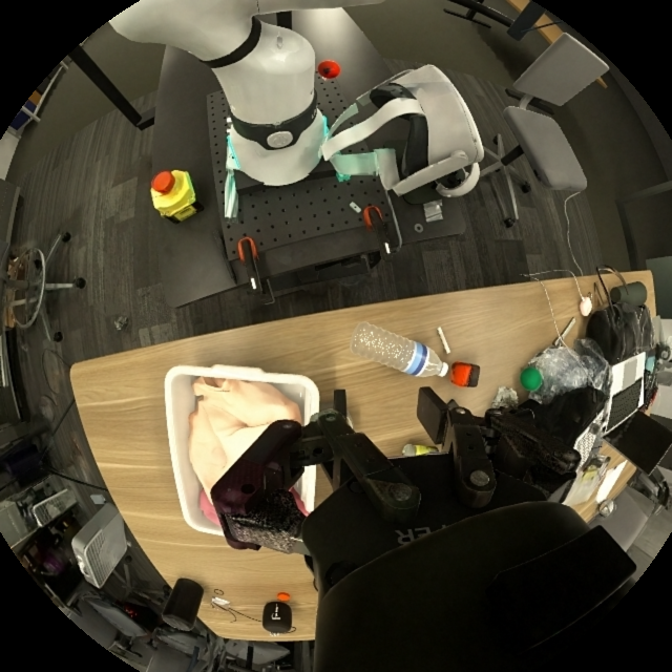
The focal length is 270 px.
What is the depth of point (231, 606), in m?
0.518
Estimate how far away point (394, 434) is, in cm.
53.1
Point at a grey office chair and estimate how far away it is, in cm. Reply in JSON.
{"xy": [534, 144], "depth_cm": 77.3}
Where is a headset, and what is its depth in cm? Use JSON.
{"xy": [431, 100], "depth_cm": 23.8}
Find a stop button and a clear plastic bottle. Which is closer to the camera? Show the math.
Stop button: at (185, 198), depth: about 36.0 cm
Clear plastic bottle: at (413, 358), depth: about 46.2 cm
Depths: 36.0 < 46.2
Closer to the camera: stop button
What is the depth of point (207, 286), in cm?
43.3
